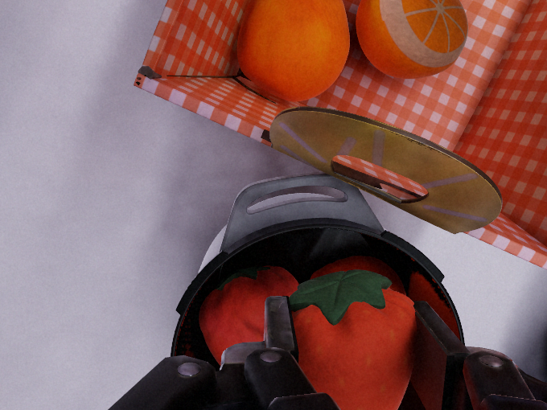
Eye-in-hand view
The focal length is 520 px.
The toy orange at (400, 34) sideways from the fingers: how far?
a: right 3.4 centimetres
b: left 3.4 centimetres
a
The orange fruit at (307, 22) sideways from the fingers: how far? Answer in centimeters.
left 0.4 centimetres
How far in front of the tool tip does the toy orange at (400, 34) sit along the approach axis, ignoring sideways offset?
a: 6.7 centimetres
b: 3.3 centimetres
a
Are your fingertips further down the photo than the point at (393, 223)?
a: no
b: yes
b
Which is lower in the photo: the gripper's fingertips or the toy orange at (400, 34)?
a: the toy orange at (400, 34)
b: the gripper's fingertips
b
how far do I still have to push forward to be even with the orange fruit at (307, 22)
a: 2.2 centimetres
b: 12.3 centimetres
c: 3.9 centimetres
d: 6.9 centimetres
d
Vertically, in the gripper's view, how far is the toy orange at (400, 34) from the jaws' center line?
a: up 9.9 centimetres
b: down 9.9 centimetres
a
